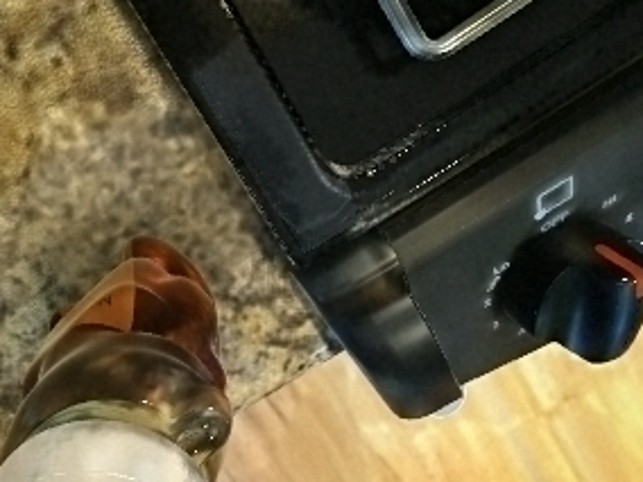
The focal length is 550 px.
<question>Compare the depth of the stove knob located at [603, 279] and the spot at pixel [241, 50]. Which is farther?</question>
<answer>The stove knob located at [603, 279].</answer>
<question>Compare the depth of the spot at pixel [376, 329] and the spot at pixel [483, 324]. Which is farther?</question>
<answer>The spot at pixel [483, 324].</answer>
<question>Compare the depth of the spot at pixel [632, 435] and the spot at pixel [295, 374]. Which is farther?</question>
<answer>The spot at pixel [632, 435].</answer>
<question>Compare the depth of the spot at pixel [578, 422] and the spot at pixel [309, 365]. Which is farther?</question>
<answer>The spot at pixel [578, 422].</answer>
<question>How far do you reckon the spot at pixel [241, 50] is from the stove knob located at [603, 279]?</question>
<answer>14.6 cm.</answer>
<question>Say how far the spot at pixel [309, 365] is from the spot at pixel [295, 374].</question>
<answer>0.7 cm.</answer>
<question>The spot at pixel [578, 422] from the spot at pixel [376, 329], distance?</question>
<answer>129.8 cm.</answer>
